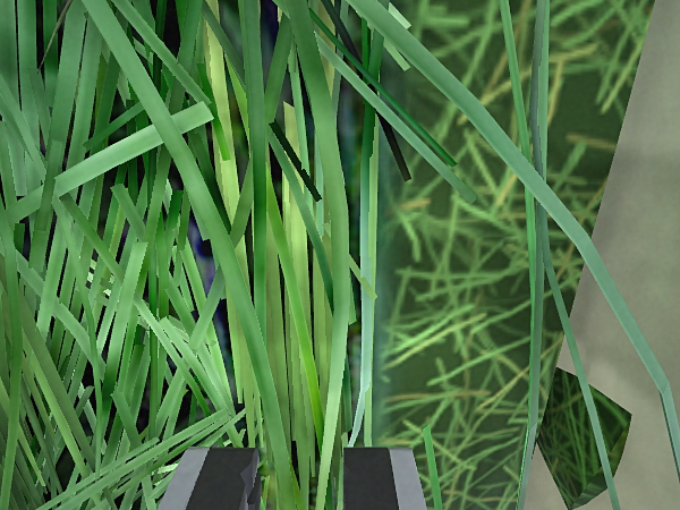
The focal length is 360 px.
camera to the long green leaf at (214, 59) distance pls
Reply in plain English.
Roughly 118 millimetres from the viewpoint.
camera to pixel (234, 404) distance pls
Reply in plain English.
Roughly 182 millimetres from the viewpoint.
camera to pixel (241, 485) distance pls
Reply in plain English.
Roughly 68 millimetres from the viewpoint.
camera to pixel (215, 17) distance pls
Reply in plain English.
Roughly 114 millimetres from the viewpoint.
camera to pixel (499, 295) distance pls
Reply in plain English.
Roughly 166 millimetres from the viewpoint.
